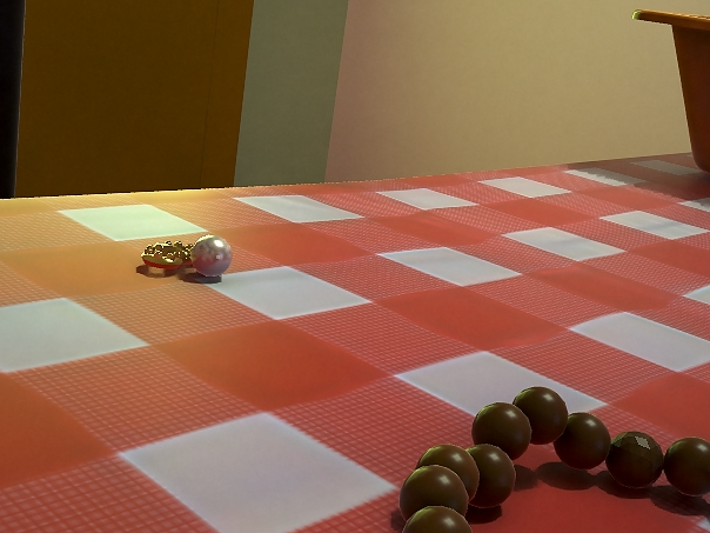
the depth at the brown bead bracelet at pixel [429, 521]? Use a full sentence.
The distance between the lens and the brown bead bracelet at pixel [429, 521] is 10.2 centimetres.

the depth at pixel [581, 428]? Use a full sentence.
The distance between the lens and pixel [581, 428] is 13.2 centimetres.

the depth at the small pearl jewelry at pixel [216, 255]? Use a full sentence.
The distance between the lens and the small pearl jewelry at pixel [216, 255] is 19.3 centimetres.

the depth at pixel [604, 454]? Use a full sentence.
The distance between the lens and pixel [604, 454] is 13.3 centimetres.

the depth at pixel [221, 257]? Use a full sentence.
The distance between the lens and pixel [221, 257] is 19.4 centimetres.

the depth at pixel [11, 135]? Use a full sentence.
The distance between the lens and pixel [11, 135] is 56.7 centimetres.

